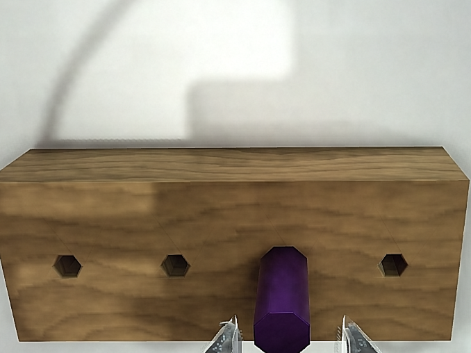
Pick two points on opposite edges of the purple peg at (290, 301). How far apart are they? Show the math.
Physical size ≈ 1.1 cm
Edges: (255, 301), (309, 301)
Size in pixels = 309 − 255 = 54 px
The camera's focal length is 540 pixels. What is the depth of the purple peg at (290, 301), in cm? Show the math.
Distance from the camera = focal length × physical size ÷ size in pixels = 540 × 1.1 ÷ 54 = 11.0 cm
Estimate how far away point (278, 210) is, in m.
0.125
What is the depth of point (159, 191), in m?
0.123
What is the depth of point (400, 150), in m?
0.141
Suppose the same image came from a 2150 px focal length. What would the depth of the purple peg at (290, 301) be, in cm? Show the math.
Distance from the camera = focal length × physical size ÷ size in pixels = 2150 × 1.1 ÷ 54 = 43.8 cm
